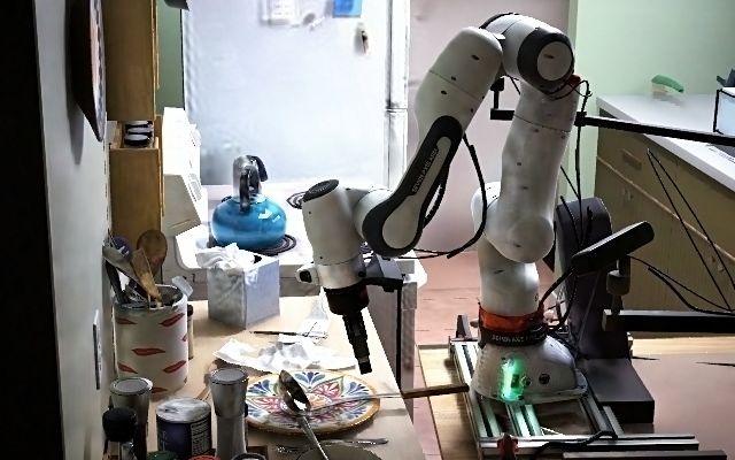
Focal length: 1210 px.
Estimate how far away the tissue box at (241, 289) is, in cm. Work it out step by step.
True size ≈ 18.9 cm
Edge pixels: (234, 242), (248, 328)
Apparent size = √((248 - 234)² + (328 - 242)²) = 87 px
Distance = focal length × true size / apparent size = 1210 × 18.9 / 87 = 262.9 cm
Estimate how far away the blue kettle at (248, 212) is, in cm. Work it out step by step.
True size ≈ 17.2 cm
Edge pixels: (213, 236), (269, 199)
Apparent size = √((269 - 213)² + (236 - 199)²) = 67 px
Distance = focal length × true size / apparent size = 1210 × 17.2 / 67 = 310.6 cm
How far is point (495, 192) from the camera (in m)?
2.27
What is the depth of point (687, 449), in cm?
214.4
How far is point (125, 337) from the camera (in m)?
2.25
